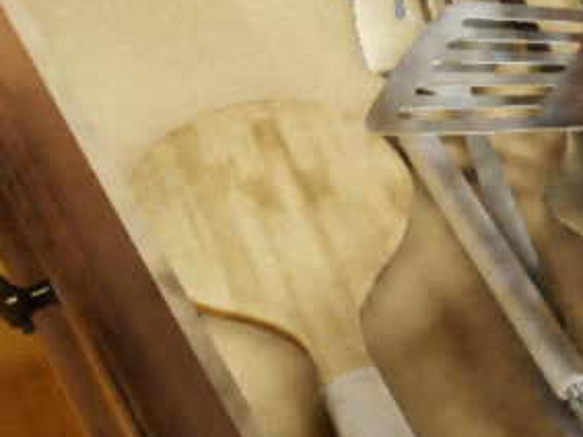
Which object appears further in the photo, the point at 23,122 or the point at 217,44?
the point at 217,44

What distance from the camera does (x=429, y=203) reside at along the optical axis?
527 mm

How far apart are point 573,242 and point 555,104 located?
51 millimetres

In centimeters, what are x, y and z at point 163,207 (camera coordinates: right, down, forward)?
(-4.6, -0.4, 52.0)

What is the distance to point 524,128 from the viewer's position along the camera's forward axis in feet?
1.633

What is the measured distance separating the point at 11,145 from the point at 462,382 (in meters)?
0.172

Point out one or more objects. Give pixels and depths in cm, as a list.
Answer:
- metal whisk (454, 200): 50.9 cm
- wooden paddle (237, 238): 51.0 cm

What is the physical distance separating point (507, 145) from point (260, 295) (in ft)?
0.387

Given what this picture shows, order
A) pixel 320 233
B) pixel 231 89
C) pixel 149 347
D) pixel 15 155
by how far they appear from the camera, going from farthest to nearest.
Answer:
pixel 231 89
pixel 320 233
pixel 15 155
pixel 149 347

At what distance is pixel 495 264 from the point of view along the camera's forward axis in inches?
19.23

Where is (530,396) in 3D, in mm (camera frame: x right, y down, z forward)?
(79, 59, 474)

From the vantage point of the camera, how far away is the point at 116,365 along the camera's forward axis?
14.08 inches

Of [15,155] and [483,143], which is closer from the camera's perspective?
[15,155]

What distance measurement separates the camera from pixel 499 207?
0.514m

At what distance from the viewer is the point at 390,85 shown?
552 millimetres

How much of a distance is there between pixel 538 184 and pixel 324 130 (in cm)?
8.3

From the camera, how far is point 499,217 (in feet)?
1.678

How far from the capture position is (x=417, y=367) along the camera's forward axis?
483 millimetres
